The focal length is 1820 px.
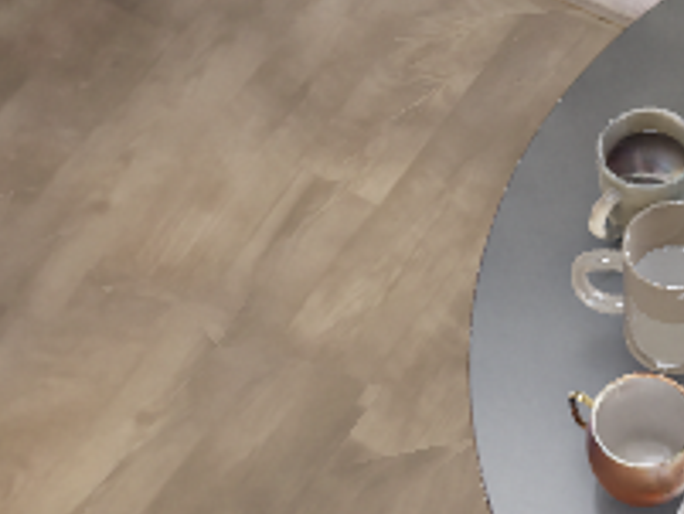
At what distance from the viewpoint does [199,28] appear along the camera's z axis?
2906 millimetres

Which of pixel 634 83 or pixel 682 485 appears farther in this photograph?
pixel 634 83

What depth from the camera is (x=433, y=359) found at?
8.268 feet

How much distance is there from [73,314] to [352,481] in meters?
0.50

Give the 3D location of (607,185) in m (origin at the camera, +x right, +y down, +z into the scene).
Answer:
(0.237, -0.064, 1.621)

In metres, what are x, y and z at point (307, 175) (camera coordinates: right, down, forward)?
(-0.050, -0.121, 2.722)

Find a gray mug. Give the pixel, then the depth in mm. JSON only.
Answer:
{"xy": [644, 148], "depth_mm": 1649}

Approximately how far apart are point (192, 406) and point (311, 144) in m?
0.46

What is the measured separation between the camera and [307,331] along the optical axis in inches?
101.37

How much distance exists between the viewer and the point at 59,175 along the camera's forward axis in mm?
2790

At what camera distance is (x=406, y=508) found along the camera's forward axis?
2.40 meters

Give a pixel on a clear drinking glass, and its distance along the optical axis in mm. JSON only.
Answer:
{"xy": [678, 338], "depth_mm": 1552}

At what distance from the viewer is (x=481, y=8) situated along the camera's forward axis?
2845 mm

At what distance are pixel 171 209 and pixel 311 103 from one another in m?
0.27

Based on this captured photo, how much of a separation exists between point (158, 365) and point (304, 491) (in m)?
0.30

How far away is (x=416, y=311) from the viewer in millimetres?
2566

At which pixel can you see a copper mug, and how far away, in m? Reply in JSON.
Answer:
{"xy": [641, 457], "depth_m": 1.568}

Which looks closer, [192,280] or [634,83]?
[634,83]

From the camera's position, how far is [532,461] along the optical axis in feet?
5.20
